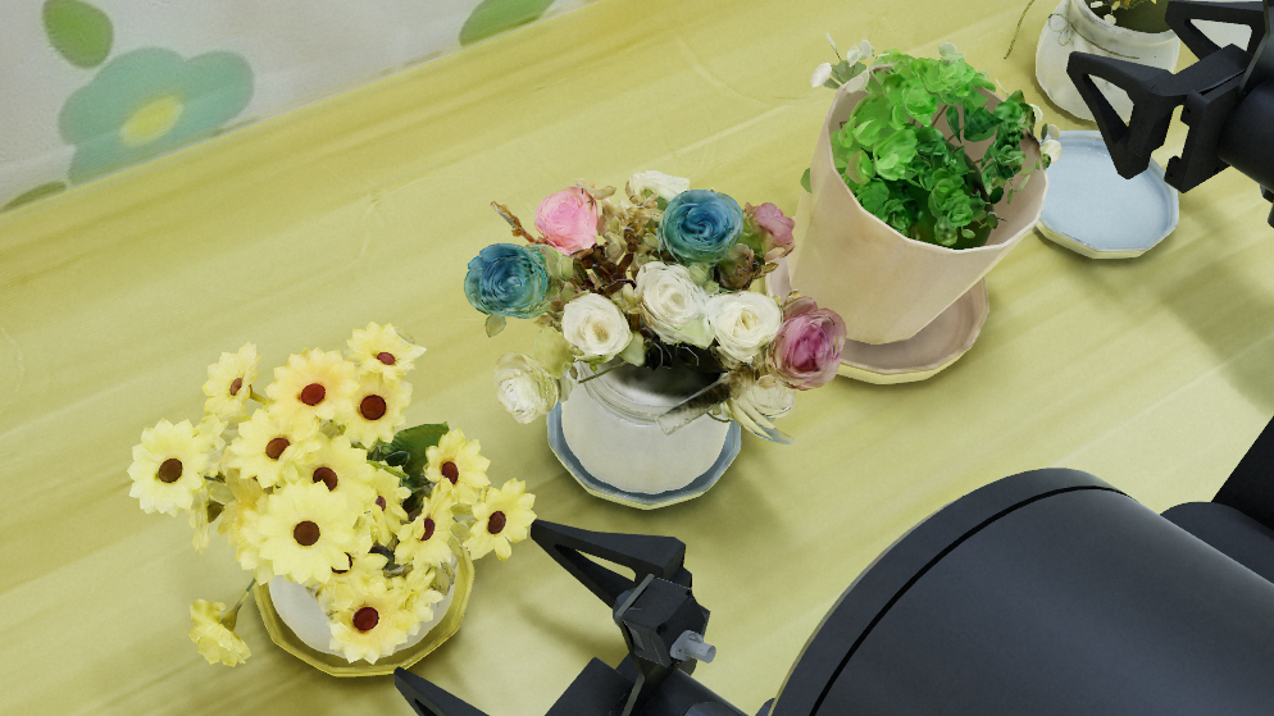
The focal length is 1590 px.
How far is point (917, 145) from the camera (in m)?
0.88
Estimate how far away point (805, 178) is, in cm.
88.8
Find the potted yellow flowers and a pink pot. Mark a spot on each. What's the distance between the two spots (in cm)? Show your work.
Potted yellow flowers: pixel (383, 521), depth ≈ 67.7 cm
Pink pot: pixel (905, 124), depth ≈ 88.1 cm
Difference across the image ≈ 32.5 cm
Depth difference = 88.1 - 67.7 = 20.4 cm
Straight-line distance = √(difference across the image² + depth difference²) = √(32.5² + 20.4²) = 38.4 cm
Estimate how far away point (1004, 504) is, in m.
0.32
